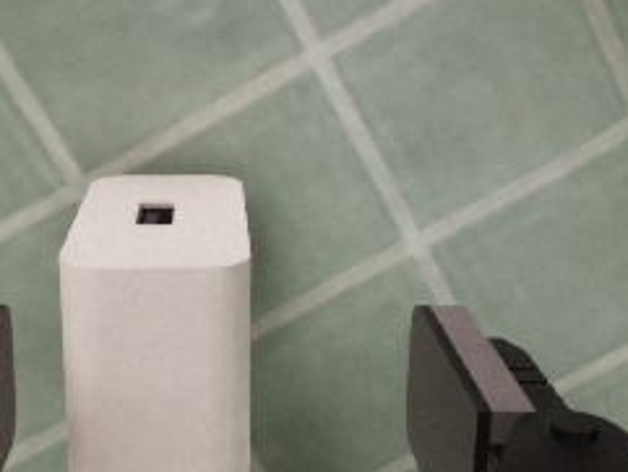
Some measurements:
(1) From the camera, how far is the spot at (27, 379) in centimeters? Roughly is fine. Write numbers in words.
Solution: nineteen centimetres
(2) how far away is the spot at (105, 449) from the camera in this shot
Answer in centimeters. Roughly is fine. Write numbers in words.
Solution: fourteen centimetres
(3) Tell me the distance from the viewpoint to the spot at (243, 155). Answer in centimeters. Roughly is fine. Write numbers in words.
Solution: eighteen centimetres
